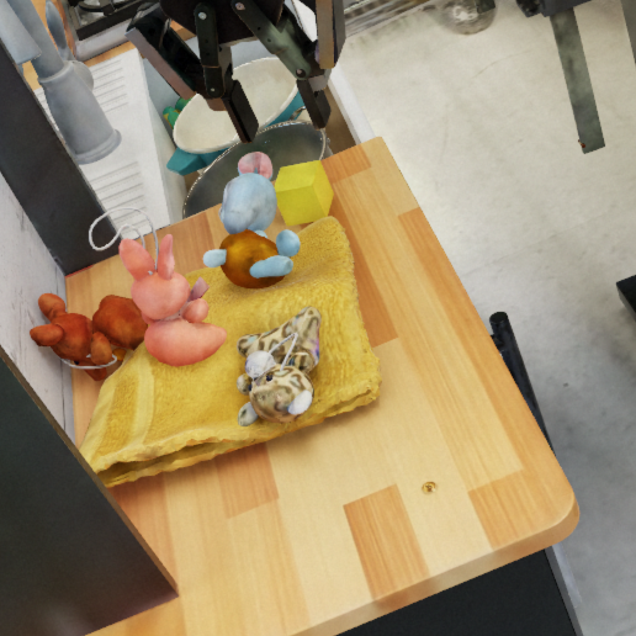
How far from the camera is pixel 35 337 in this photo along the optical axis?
30.74 inches

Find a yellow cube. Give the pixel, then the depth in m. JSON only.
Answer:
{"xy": [307, 191], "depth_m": 0.856}

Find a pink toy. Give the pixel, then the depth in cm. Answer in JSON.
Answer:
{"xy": [185, 305], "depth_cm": 75.5}

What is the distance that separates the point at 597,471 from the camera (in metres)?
1.398

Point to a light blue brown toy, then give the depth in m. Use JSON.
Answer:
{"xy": [252, 210], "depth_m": 0.797}

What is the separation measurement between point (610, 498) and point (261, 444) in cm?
73.3

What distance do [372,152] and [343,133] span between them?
206 millimetres

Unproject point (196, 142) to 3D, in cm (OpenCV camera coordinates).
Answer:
(-10.8, -15.6, 115.7)

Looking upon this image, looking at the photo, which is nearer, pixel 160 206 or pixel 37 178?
pixel 37 178

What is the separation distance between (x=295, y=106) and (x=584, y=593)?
0.566m

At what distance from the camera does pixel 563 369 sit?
5.027 ft

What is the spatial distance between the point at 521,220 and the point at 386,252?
0.990 meters

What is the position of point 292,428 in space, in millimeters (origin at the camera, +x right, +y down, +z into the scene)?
(-14, 60, 709)

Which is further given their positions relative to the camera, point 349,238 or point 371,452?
point 349,238

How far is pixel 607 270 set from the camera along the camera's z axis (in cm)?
163.7

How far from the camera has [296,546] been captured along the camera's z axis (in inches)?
25.84

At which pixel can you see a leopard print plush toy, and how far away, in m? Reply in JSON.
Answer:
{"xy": [284, 395], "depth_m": 0.688}

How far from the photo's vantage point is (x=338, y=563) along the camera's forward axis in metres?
0.638

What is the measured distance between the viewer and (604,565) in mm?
1305

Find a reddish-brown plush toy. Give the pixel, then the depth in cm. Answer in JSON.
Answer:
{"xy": [81, 333], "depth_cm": 80.3}

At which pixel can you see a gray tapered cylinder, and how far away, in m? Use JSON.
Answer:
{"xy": [94, 125], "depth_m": 1.041}

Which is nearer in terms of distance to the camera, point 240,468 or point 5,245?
point 240,468

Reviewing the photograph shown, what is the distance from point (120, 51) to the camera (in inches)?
47.51
